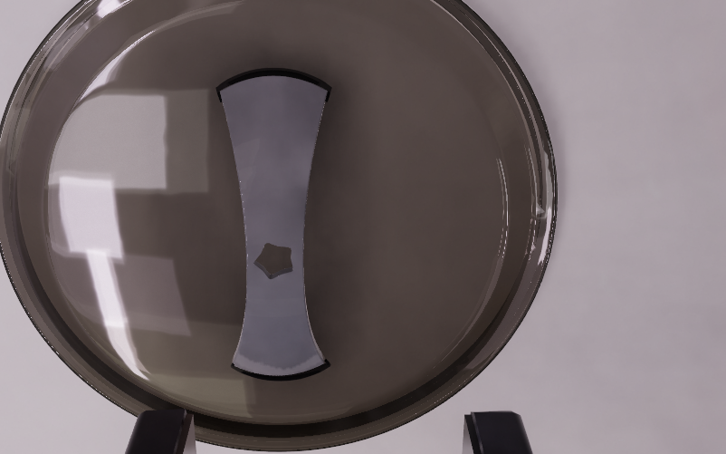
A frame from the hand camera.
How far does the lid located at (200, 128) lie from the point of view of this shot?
160 mm

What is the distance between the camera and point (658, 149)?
180 mm

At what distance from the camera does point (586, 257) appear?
190 mm

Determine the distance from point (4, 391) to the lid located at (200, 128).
83 mm

